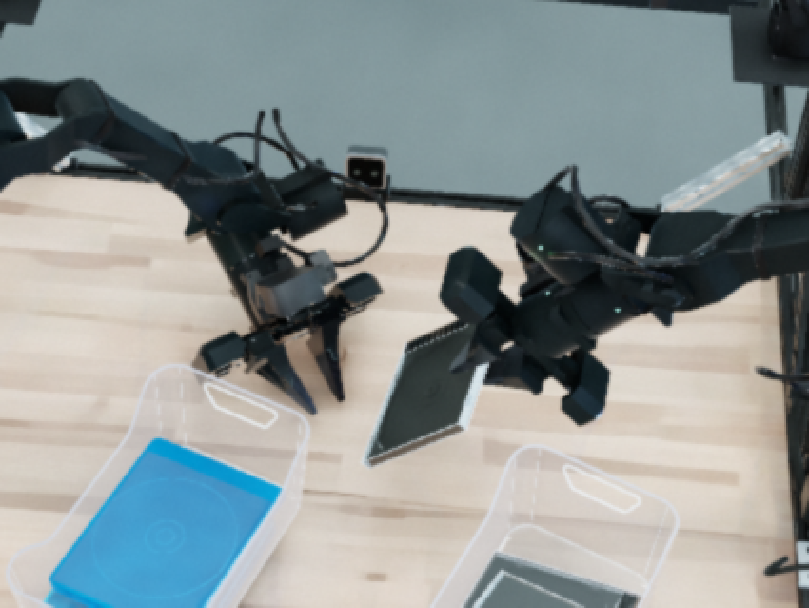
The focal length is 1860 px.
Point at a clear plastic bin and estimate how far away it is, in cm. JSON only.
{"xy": [615, 555], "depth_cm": 165.0}
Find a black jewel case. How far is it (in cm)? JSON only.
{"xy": [408, 420], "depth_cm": 163.2}
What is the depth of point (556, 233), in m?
1.474
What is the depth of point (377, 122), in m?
3.090
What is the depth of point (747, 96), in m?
3.186
